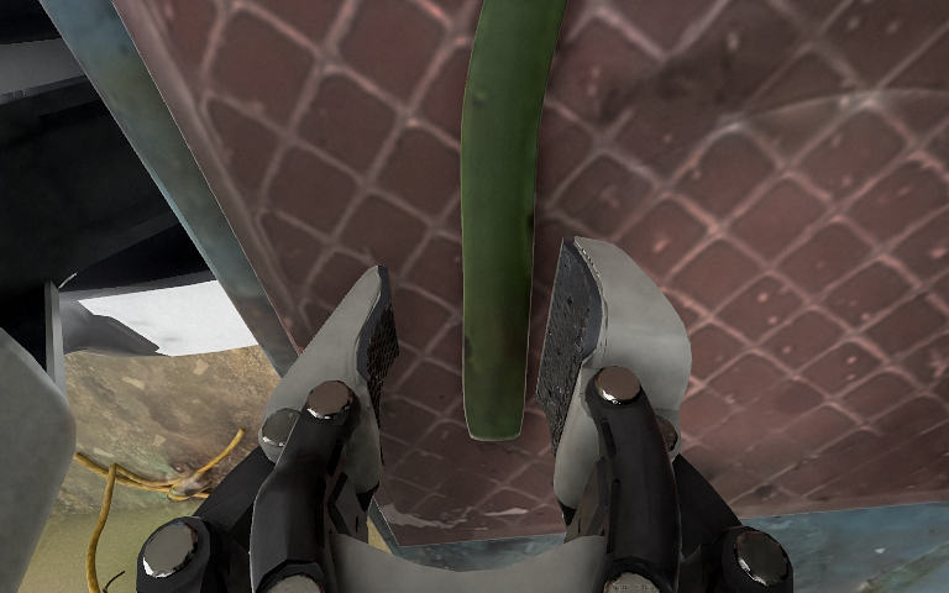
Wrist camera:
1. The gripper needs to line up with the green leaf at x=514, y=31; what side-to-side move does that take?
10 mm to the right.
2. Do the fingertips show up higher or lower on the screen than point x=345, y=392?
Higher.
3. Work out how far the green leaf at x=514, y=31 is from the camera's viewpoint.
109 mm.
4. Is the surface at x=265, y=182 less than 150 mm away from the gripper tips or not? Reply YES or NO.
YES.
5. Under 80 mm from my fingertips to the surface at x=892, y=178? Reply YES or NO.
NO.
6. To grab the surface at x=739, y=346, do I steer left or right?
Right.
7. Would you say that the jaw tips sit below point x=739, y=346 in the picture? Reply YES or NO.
NO.
